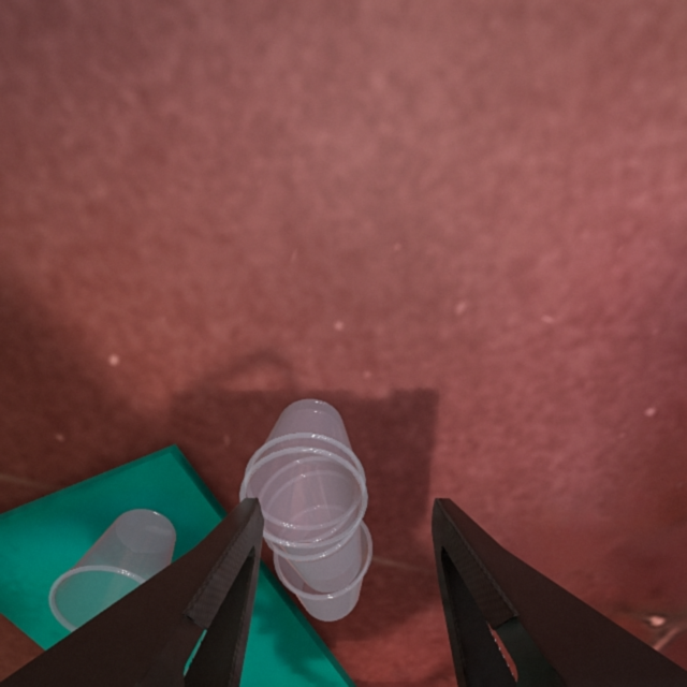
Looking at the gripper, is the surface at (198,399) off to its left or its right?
Left.
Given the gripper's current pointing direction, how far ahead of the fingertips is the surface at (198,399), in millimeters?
45 millimeters.
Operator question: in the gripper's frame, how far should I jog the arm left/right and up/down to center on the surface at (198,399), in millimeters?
Left by 60 millimeters and up by 17 millimeters.
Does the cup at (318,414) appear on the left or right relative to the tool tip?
Left.
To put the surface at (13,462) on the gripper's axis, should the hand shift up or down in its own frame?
Down.
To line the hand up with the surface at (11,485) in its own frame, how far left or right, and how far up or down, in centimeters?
Left by 14.7 centimeters and down by 2.5 centimeters.
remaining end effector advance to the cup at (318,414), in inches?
1.1 inches.
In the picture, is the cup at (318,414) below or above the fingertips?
Above.
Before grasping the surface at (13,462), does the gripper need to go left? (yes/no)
Yes.
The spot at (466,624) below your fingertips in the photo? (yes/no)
Yes.
